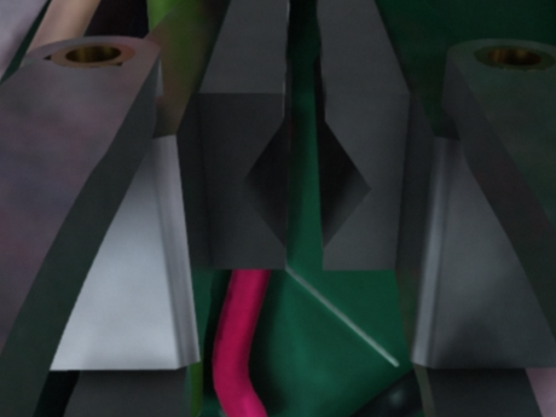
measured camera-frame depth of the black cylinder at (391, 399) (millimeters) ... 130
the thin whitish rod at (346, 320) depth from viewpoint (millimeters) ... 136
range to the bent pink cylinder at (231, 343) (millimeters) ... 133
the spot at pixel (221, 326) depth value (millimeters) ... 133
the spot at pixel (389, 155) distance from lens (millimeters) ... 64
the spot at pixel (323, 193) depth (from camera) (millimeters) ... 79
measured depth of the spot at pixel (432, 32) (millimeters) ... 75
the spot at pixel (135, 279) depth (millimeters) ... 56
